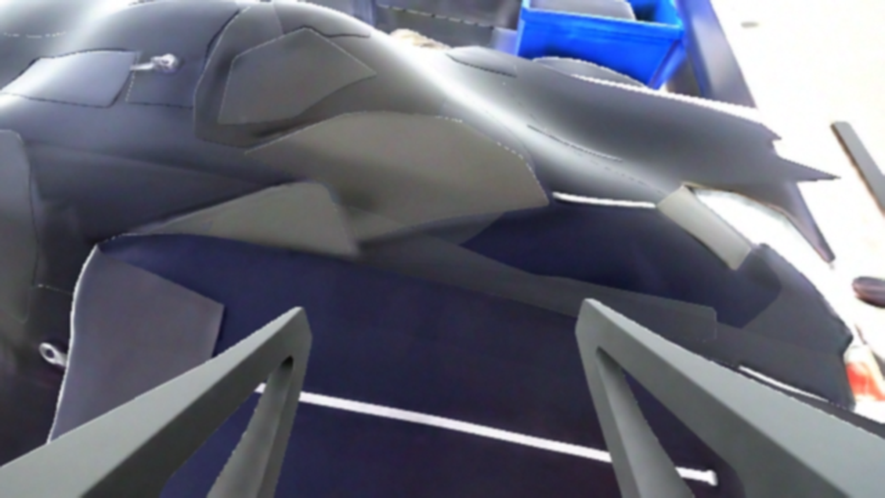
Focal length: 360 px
Measured against the claw, the spot at pixel x=231, y=230 lies left.
Measured against the claw, the spot at pixel x=357, y=497 lies left.
Measured against the claw, the spot at pixel x=217, y=187 lies left.
The spot at pixel x=357, y=497 lies ahead of the gripper tips, along the gripper axis, by 5 mm.
Along the camera's viewing axis, the spot at pixel x=217, y=187 is 215 mm out.
